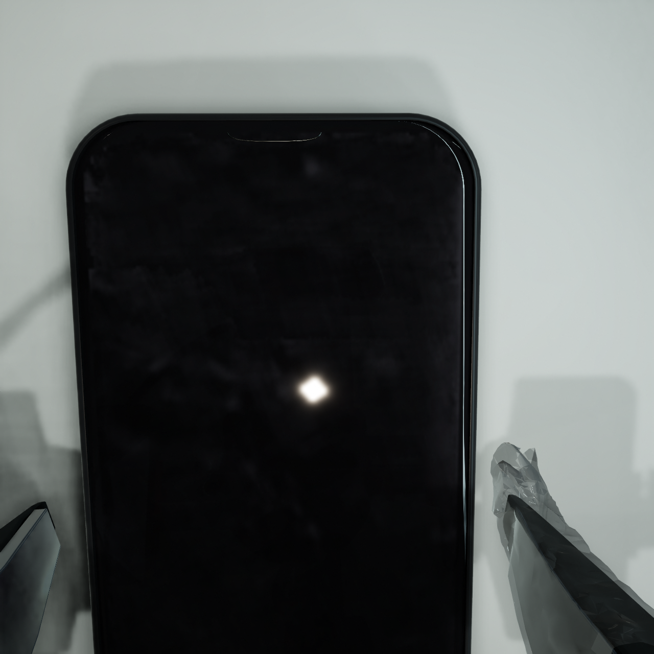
I need the actual distance from the smartphone at (257,426) to the spot at pixel (459,168), not the on-screen one.
1) 65 mm
2) 38 mm
1
What's the distance to the spot at pixel (464,447) from the camera position?
1) 107 mm
2) 55 mm
1
Which is farther out, the spot at pixel (625,548) or the spot at pixel (459,168)?
1) the spot at pixel (459,168)
2) the spot at pixel (625,548)
2
At what distance from the camera does the smartphone at (257,426) appear?
1) 105 mm
2) 178 mm
3) 62 mm
4) 302 mm
1
In three-dimensional space, how far apart are the spot at pixel (316,215) and the spot at pixel (429,186)?
1) 23 mm
2) 48 mm
1
